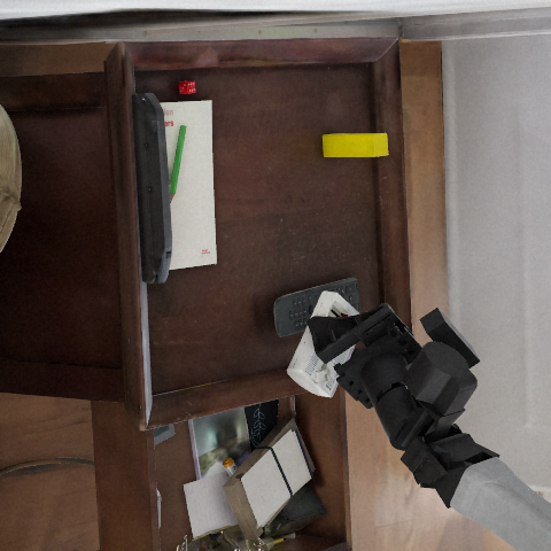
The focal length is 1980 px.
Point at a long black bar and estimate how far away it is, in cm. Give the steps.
Position in the image: (155, 183)
Opposite edges: (147, 93), (158, 283)
Span in the image = √((158 − 147)² + (283 − 93)²) = 190 px
Real span ≈ 20.9 cm
Depth = focal length × real span / span in the image = 1980 × 20.9 / 190 = 217.8 cm
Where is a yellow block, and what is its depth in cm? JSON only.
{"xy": [372, 149], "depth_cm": 241.9}
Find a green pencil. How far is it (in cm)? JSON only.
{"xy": [177, 152], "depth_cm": 224.2}
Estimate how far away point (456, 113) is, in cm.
377.7
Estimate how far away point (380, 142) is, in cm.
242.6
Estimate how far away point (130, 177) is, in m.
2.160
